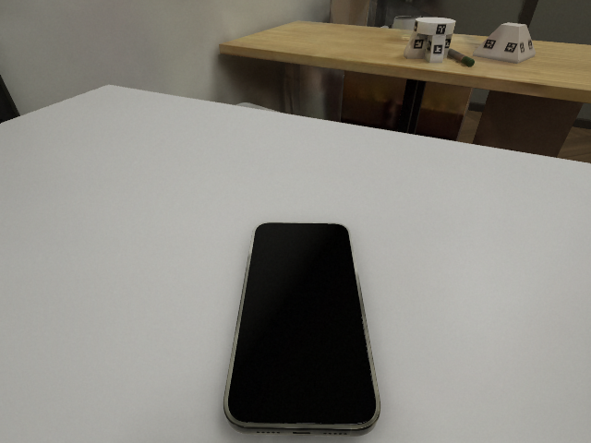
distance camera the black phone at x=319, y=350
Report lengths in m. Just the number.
0.187
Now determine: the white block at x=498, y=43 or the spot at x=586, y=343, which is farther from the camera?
white block at x=498, y=43
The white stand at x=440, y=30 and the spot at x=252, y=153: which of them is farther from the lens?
white stand at x=440, y=30
